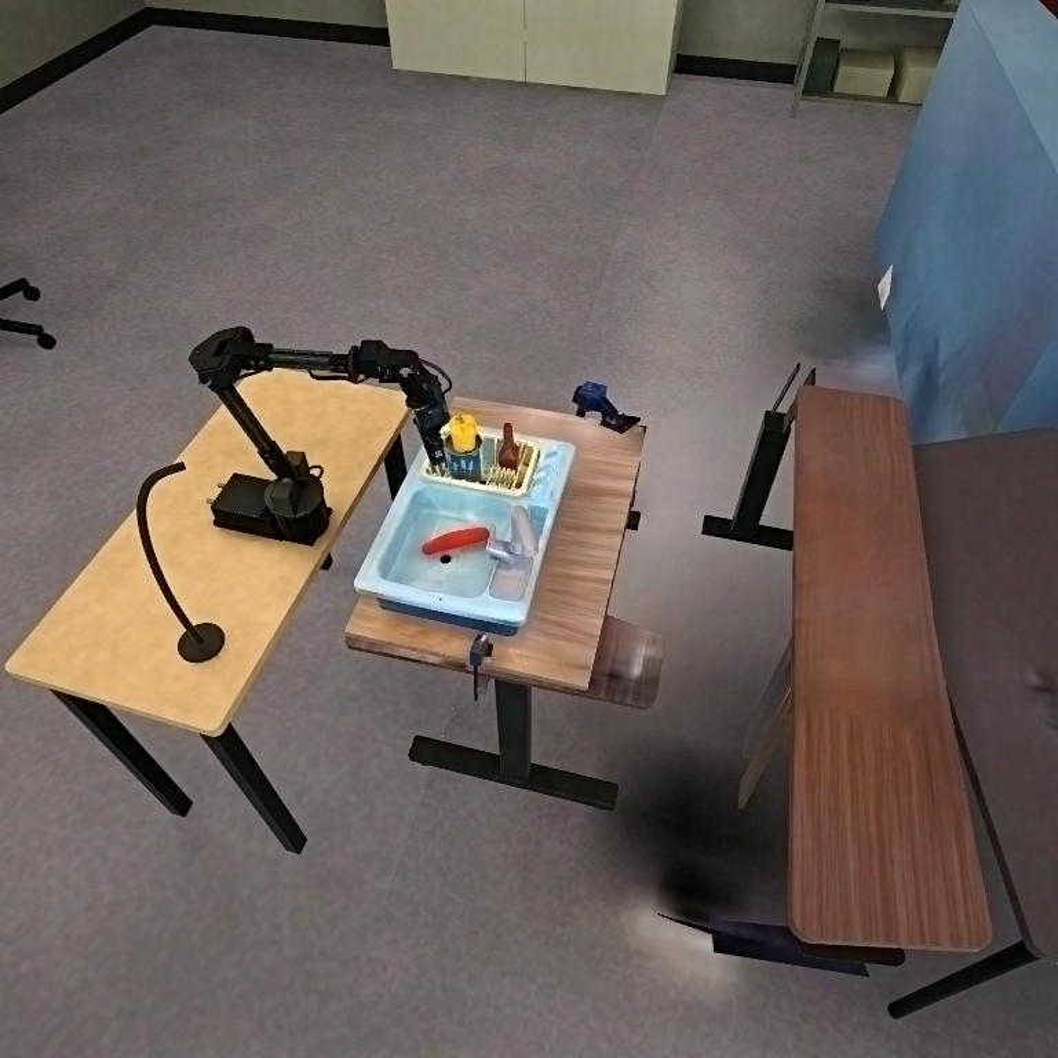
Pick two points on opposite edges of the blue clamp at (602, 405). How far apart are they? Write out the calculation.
True size ≈ 14.3 cm
Endpoints: (574, 394), (640, 420)
Size in the image = sqrt((640 - 574)^2 + (420 - 394)^2) = 71 px
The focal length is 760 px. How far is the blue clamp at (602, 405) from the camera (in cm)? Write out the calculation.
Depth = focal length * true size / size in the image = 760 * 14.3 / 71 = 153.1 cm
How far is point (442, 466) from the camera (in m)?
1.381
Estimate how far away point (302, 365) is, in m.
1.089
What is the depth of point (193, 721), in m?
1.139
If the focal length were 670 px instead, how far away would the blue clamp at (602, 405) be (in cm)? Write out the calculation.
Depth = focal length * true size / size in the image = 670 * 14.3 / 71 = 134.9 cm
